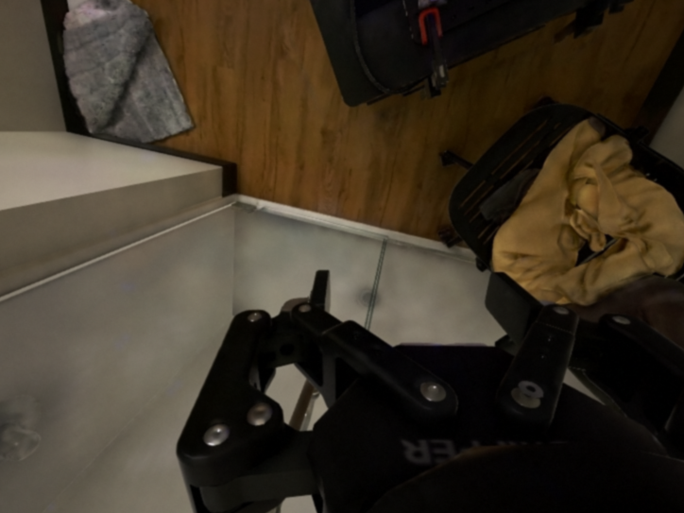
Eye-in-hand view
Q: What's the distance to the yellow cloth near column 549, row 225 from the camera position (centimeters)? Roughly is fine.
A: 74cm.
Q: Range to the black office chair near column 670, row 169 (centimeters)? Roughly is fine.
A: 67cm.
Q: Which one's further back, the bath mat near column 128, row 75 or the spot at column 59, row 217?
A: The bath mat near column 128, row 75.
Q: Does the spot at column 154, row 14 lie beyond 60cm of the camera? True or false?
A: True.
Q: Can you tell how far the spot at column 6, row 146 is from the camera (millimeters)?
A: 1002mm.
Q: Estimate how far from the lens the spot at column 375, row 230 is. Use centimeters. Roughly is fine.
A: 138cm.
